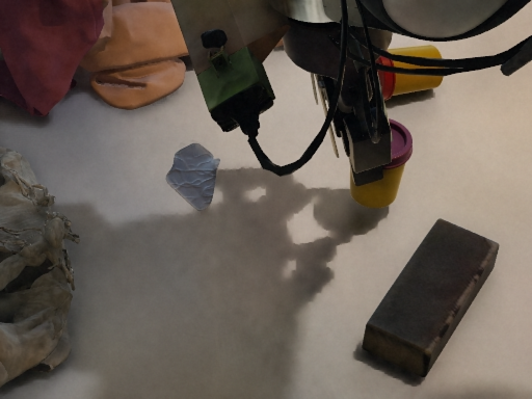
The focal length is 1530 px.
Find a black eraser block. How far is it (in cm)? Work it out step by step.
Pixel: (426, 301)
Endpoints: (399, 276), (463, 316)
Apparent size = √((463 - 399)² + (316 - 276)²) = 75 px
Physical size ≈ 5.4 cm
Distance = focal length × physical size / apparent size = 1530 × 5.4 / 75 = 110.2 cm
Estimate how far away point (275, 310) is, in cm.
109.4
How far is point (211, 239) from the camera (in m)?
1.139
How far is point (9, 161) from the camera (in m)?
1.127
